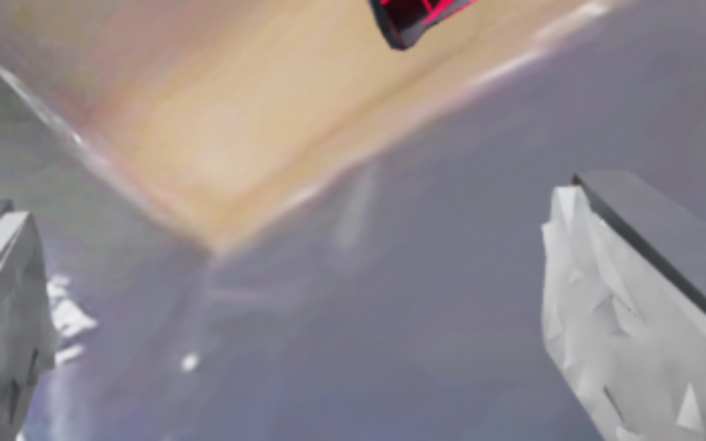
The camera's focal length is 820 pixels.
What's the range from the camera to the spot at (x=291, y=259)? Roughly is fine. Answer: ~43 centimetres
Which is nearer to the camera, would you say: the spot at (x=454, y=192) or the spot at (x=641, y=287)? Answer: The spot at (x=641, y=287)
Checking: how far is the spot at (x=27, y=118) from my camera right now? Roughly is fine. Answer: ~45 centimetres
